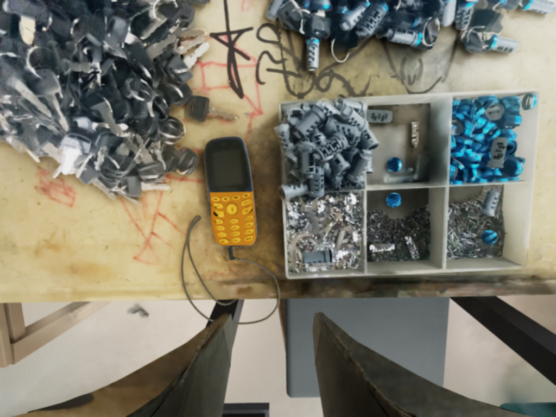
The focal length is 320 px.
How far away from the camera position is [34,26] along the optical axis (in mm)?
283

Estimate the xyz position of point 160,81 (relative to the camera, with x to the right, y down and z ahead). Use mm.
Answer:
(-126, -137, 345)

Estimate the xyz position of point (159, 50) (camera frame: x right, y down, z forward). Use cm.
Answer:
(-11.9, -15.8, 32.1)

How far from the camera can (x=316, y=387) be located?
727mm

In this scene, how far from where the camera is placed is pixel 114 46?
0.312 metres

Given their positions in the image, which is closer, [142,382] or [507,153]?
[142,382]

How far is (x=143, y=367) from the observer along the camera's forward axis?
69 mm

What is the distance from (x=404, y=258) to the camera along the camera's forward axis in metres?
0.367

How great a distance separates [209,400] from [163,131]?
302 millimetres

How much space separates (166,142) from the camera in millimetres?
351

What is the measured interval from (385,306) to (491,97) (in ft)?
1.634

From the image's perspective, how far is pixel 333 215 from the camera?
340 millimetres

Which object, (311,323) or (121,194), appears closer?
(121,194)

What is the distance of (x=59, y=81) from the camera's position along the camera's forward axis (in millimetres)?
277

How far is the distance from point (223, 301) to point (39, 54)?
61.5 centimetres

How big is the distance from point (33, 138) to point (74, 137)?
4.0 cm
